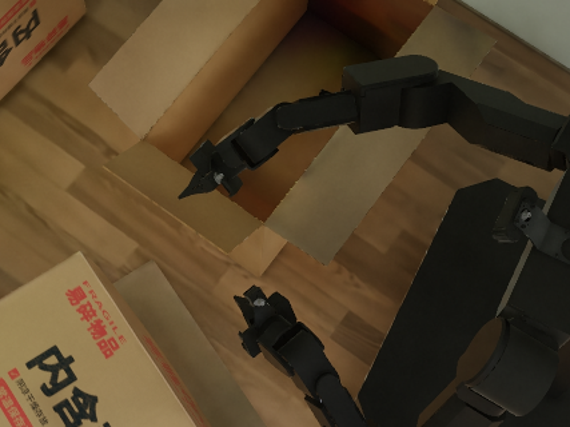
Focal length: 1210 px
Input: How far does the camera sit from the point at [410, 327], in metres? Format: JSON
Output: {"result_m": 2.37}
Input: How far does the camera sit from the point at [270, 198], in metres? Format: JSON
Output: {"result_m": 2.70}
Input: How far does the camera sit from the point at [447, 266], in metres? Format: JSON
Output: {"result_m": 2.42}
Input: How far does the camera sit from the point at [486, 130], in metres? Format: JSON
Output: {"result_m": 2.08}
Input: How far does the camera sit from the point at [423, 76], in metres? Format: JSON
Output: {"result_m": 2.12}
